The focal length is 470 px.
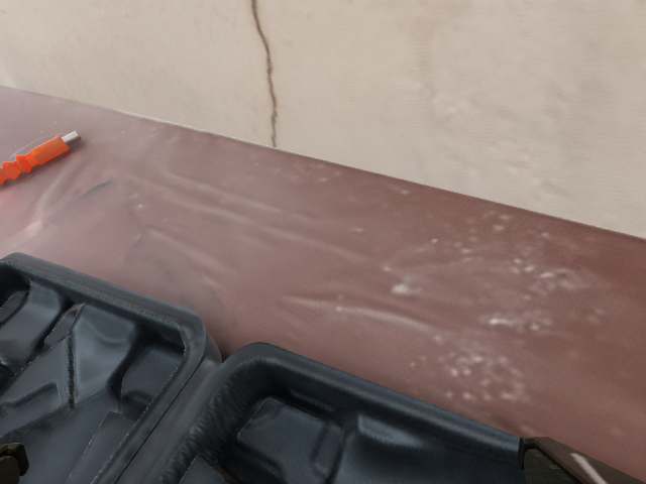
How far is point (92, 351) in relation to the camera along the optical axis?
0.239 m

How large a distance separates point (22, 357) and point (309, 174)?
19.3cm

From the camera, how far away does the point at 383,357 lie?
7.92 inches

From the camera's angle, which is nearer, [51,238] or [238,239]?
[238,239]

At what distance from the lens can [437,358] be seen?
7.63 inches

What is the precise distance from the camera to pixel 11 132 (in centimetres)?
52.4

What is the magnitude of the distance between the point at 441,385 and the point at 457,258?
0.217 feet

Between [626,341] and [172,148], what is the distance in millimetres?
338

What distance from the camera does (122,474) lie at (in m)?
0.171

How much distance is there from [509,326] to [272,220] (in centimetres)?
14.9

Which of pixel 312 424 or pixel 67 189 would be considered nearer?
pixel 312 424

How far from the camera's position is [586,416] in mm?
163

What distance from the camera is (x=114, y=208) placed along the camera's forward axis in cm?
34.9

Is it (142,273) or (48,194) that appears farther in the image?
(48,194)

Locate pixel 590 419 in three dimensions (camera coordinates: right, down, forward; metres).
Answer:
(0.092, 0.061, 0.162)

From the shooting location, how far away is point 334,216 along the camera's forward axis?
0.896ft

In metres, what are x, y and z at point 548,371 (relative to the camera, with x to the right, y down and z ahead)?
(0.085, 0.049, 0.178)

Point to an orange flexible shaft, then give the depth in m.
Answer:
(16, 167), 0.425 m
